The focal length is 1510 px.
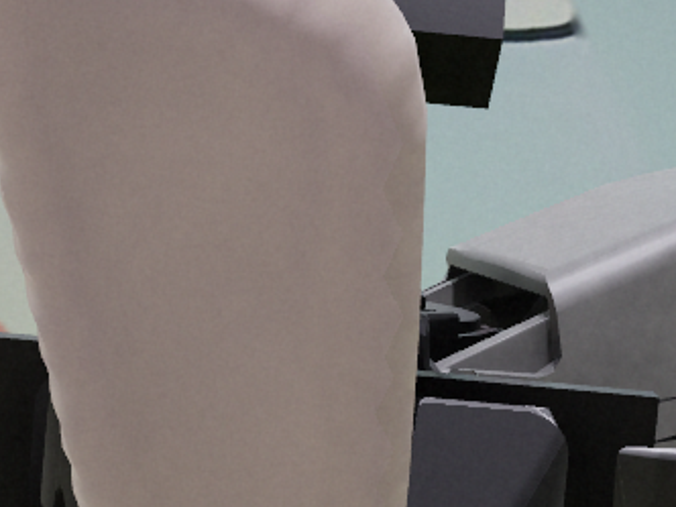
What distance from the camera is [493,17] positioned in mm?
212

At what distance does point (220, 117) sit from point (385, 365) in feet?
0.070

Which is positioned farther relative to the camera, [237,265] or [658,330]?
[658,330]

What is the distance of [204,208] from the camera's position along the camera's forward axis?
96 mm

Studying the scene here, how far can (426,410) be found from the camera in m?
0.197

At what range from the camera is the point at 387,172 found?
9.6 centimetres

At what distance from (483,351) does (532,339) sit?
0.43 inches

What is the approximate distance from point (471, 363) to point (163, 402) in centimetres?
21.6

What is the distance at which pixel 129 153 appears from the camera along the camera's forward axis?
9.4 centimetres

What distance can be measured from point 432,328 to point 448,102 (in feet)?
0.328

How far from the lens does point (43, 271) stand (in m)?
0.100

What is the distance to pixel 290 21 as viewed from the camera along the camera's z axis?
9.1cm

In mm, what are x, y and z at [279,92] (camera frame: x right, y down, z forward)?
(-4, -10, 92)

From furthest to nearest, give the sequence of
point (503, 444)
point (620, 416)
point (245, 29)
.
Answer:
1. point (620, 416)
2. point (503, 444)
3. point (245, 29)

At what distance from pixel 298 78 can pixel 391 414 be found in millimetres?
27

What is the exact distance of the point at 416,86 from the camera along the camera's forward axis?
0.097 metres

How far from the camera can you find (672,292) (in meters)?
0.316

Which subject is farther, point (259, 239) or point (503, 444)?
point (503, 444)

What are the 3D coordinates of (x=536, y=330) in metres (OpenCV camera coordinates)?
(0.042, 0.016, 0.317)

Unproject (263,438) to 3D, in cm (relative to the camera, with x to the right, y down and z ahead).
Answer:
(-0.5, 1.3, 10.3)

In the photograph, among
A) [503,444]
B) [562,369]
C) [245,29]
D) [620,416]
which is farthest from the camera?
[562,369]

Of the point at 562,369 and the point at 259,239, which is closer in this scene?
the point at 259,239
